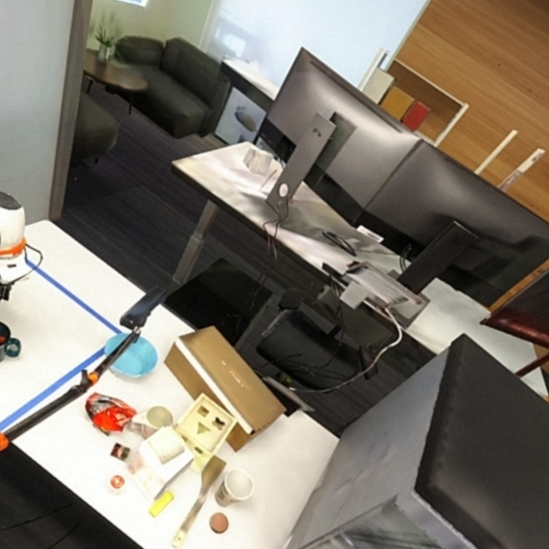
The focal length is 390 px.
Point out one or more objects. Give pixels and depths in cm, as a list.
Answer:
- white box (149, 472): 93.6 cm
- cardboard box (239, 388): 126.2 cm
- wooden shape sorter box (198, 462): 107.8 cm
- pale yellow shape sorter (194, 418): 109.5 cm
- red snack bag (114, 415): 102.7 cm

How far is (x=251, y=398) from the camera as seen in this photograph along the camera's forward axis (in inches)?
49.29

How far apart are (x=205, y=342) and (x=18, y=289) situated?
2.200 ft

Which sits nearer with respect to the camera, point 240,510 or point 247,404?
point 240,510

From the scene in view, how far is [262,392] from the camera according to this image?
51.61 inches

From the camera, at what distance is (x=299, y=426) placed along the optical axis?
144.6cm

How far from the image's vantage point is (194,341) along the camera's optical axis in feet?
4.33

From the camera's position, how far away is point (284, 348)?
2.10 m

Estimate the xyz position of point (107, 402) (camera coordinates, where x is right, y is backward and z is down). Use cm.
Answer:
(-48.5, -105.2, 37.5)

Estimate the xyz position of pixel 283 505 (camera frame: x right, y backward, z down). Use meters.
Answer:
(0.030, -1.159, 0.745)

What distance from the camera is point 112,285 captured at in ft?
5.00

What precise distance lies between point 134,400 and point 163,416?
0.432 ft

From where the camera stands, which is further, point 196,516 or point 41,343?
point 41,343

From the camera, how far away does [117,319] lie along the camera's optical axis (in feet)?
4.60

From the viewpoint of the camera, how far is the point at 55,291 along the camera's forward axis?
135.9 cm

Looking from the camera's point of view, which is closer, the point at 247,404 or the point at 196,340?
the point at 247,404

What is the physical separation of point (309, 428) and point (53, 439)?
0.91 metres

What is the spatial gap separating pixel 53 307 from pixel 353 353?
1.70m
